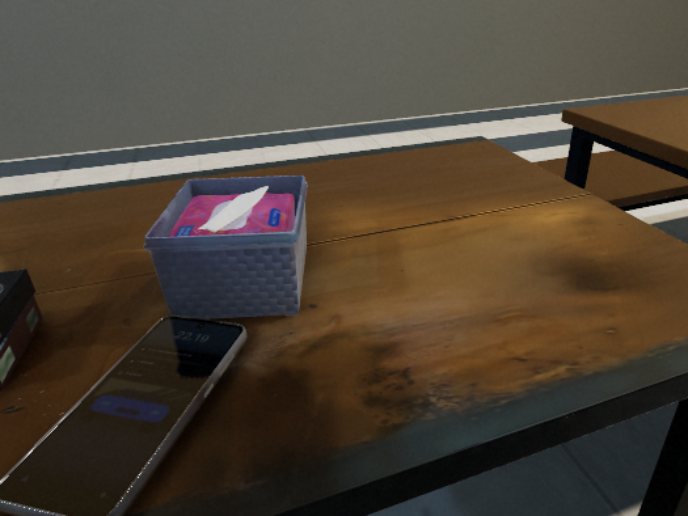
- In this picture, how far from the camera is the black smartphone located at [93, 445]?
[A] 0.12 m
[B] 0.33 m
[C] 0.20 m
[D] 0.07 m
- [B]
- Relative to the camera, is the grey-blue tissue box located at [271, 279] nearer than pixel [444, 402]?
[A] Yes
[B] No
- [B]
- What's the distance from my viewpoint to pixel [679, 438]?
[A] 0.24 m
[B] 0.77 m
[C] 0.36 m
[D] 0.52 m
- [D]
